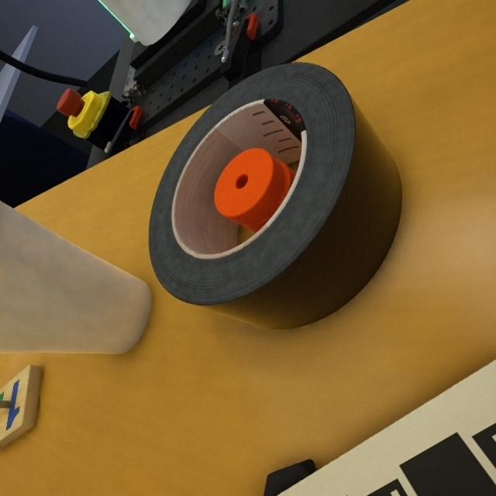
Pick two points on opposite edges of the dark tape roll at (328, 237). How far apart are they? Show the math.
Real size ≈ 11.0 cm
Opposite edges: (160, 283), (378, 135)
Apparent size = sqrt((378 - 160)^2 + (283 - 135)^2) = 263 px
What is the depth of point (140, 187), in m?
0.33
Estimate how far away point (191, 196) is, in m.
0.19
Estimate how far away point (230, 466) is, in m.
0.17
